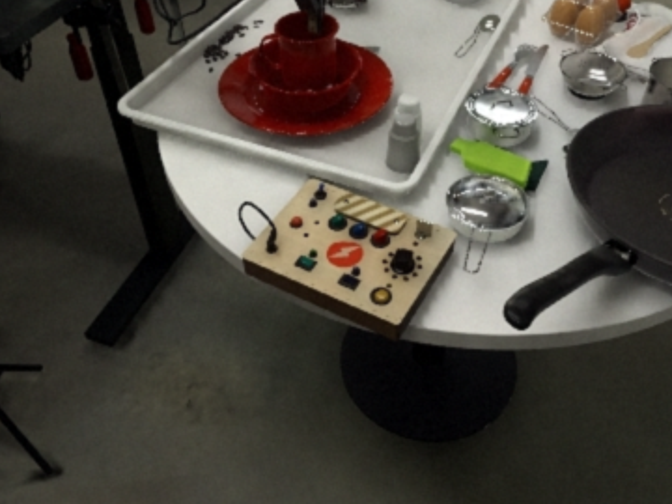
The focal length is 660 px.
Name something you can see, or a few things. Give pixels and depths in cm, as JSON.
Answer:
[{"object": "wooden board", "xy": [316, 232], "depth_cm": 75.7}, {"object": "red mug", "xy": [301, 49], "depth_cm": 88.9}]

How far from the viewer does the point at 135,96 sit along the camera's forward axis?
953 mm

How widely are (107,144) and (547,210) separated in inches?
64.76

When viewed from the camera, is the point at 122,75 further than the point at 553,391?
No

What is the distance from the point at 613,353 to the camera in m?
1.526

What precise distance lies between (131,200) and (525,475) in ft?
4.165

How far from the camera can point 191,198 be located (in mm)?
844

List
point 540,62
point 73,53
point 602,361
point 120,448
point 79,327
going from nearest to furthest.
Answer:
1. point 540,62
2. point 73,53
3. point 120,448
4. point 602,361
5. point 79,327

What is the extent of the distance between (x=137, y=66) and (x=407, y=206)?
0.796 m

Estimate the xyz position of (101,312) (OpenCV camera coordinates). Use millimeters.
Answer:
(-541, 137, 1574)

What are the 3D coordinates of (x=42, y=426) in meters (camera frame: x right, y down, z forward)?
(-0.615, 0.363, 1.447)

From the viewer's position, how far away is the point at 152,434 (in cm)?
142.7

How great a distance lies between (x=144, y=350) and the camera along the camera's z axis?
5.153ft

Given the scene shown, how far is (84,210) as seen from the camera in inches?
74.77

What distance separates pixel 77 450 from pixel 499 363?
912 millimetres

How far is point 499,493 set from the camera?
4.324ft

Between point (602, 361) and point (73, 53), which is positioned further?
point (602, 361)

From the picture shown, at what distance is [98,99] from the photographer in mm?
2274
